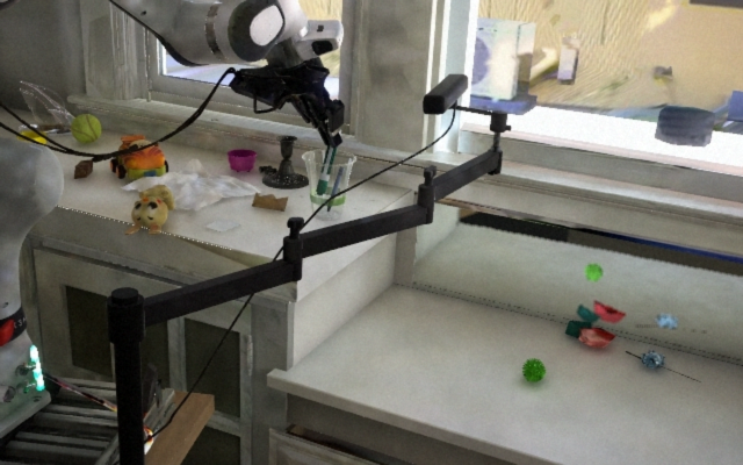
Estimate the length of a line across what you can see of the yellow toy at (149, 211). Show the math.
True span ≈ 5.4 cm
Opposite edges: (134, 205), (166, 218)
Span in pixels = √((166 − 134)² + (218 − 205)²) = 35 px
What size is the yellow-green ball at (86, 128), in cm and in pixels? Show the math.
True span ≈ 6.3 cm
Opposite edges: (71, 128), (101, 128)
Span in pixels = 101 − 71 = 30 px
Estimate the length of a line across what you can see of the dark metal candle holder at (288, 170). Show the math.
True span ≈ 10.7 cm
Opposite edges: (285, 136), (285, 189)
Span in pixels = 189 − 136 = 53 px
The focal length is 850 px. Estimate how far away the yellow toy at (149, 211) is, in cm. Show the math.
Distance from the camera = focal length × true span / span in pixels = 850 × 5.4 / 35 = 131.1 cm
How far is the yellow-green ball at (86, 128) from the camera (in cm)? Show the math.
Distance from the camera = focal length × true span / span in pixels = 850 × 6.3 / 30 = 178.5 cm
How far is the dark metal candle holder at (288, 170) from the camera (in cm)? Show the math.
Distance from the camera = focal length × true span / span in pixels = 850 × 10.7 / 53 = 171.6 cm
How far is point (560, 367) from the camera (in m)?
1.472
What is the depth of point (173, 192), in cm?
156.0
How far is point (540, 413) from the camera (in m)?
1.332
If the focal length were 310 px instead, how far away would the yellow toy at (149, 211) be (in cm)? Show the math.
Distance from the camera = focal length × true span / span in pixels = 310 × 5.4 / 35 = 47.8 cm
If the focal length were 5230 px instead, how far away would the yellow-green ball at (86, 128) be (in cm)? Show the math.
Distance from the camera = focal length × true span / span in pixels = 5230 × 6.3 / 30 = 1098.3 cm
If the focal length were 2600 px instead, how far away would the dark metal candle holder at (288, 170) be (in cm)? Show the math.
Distance from the camera = focal length × true span / span in pixels = 2600 × 10.7 / 53 = 524.9 cm
